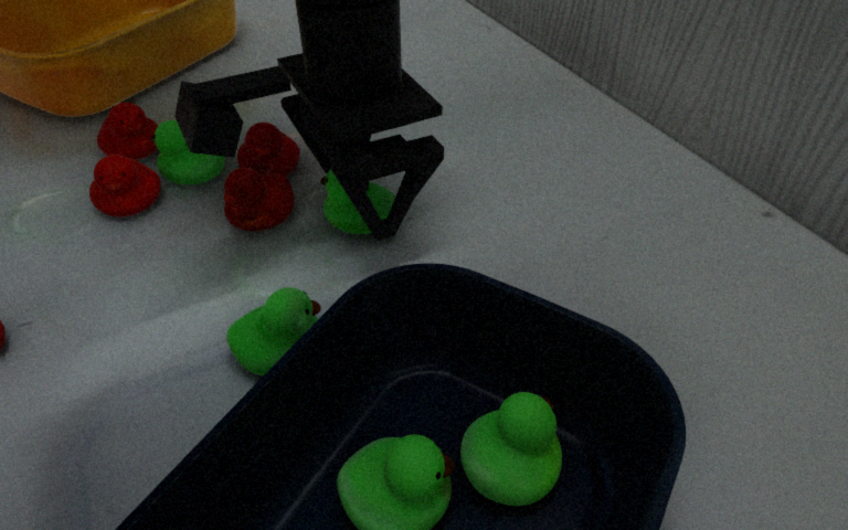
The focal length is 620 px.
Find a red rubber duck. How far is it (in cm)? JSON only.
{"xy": [136, 194], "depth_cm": 44.0}
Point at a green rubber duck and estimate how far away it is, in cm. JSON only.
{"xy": [410, 464], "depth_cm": 26.3}
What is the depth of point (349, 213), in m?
0.425
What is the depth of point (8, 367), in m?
0.353
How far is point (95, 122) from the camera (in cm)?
54.2
